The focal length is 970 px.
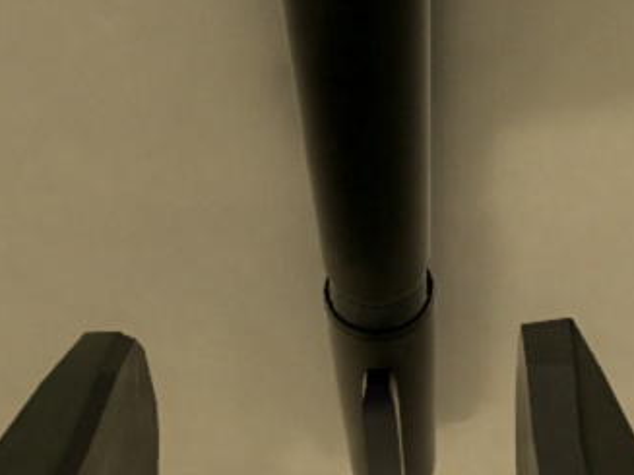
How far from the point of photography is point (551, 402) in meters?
0.07

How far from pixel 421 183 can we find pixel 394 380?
1.15 inches

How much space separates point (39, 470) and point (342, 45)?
0.04 m

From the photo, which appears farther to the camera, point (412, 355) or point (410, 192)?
point (412, 355)

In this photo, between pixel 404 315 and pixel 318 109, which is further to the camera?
pixel 404 315

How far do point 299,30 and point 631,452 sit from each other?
0.04m

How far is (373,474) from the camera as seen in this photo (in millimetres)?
118

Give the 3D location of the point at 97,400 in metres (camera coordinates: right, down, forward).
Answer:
(-0.016, 0.012, 0.075)

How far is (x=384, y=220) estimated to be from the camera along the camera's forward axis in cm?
8.2

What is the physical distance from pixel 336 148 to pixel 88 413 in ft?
0.09

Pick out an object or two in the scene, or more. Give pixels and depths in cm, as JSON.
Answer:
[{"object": "black cylinder", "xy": [390, 369], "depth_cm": 10.2}]

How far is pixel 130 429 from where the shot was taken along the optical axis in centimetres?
8.1

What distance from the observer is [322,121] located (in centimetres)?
7.3

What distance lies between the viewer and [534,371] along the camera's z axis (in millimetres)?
74

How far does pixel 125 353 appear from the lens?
0.263 ft

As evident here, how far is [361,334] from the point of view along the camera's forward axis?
9.7cm

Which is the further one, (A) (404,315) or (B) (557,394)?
(A) (404,315)

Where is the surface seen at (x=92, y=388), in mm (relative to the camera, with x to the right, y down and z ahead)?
(-17, 11, 76)
